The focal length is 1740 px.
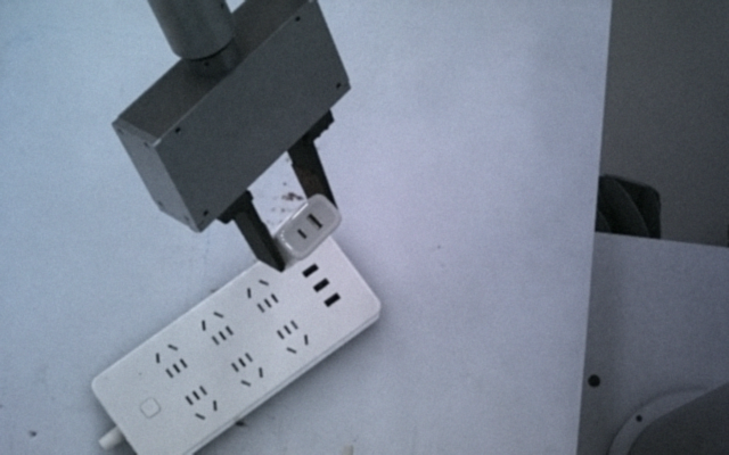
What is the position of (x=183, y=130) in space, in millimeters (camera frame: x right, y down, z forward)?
(-111, -60, 1076)

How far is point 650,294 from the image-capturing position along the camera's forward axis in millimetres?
1733

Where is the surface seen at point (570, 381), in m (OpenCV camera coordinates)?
(0.159, 0.119, 1.346)

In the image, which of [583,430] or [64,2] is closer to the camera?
[64,2]

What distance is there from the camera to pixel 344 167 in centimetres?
137.4

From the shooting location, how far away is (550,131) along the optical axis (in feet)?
4.561

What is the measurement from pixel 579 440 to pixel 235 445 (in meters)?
0.486

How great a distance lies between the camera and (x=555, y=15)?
141.2 centimetres

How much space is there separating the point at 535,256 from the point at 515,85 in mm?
140

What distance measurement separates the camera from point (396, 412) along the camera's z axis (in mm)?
1333

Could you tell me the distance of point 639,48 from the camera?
6.908 feet

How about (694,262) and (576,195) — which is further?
(694,262)

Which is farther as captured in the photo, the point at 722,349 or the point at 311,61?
the point at 722,349

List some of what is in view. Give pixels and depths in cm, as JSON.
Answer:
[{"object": "white power strip", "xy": [187, 373], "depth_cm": 130.1}, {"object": "white usb wall charger", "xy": [314, 214], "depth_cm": 119.6}]

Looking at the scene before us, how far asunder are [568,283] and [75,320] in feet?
1.256

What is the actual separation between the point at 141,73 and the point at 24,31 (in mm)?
99

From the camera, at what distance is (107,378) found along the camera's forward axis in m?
1.297

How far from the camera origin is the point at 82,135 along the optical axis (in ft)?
4.487
